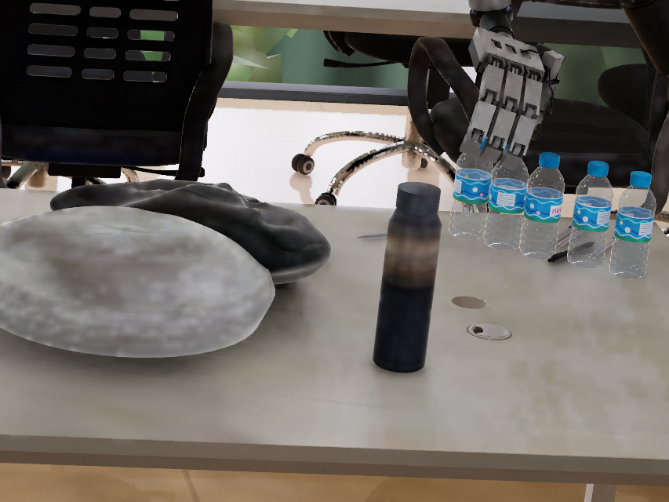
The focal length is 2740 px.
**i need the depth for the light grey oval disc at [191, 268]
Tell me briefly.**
Roughly 3.62 m.

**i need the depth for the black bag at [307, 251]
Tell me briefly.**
Roughly 3.77 m.

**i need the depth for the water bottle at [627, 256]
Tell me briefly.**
Roughly 4.17 m.

